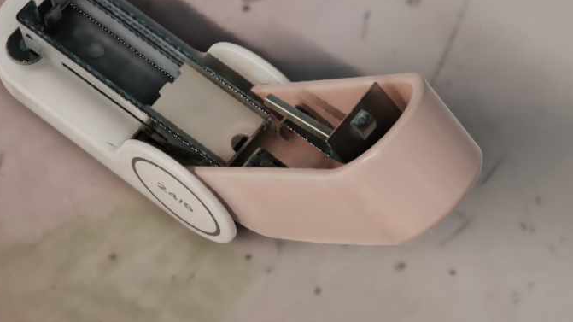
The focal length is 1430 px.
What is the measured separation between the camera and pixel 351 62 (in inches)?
11.18

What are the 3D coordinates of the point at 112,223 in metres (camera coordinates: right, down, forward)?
(-0.033, 0.012, 0.270)

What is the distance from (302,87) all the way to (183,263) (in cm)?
4.6

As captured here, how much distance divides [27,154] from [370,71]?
0.225ft

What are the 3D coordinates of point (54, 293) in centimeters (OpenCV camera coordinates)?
(-4.3, 2.4, 26.4)

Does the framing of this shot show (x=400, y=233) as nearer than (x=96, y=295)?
Yes

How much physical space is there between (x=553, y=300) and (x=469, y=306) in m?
0.016

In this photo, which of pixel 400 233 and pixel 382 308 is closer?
pixel 400 233

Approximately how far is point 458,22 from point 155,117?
7.0 centimetres

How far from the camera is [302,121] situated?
225 mm

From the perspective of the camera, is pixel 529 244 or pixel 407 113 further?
pixel 529 244

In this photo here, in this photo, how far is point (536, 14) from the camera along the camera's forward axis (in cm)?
28.9

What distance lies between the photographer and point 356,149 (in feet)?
0.692

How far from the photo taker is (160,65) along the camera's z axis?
0.267m

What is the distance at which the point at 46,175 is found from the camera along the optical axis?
0.897ft

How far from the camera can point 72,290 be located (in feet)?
0.868

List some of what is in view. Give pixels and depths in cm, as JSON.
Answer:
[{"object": "pink stapler", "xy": [178, 113], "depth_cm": 25.7}]

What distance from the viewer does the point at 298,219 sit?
23.1 centimetres
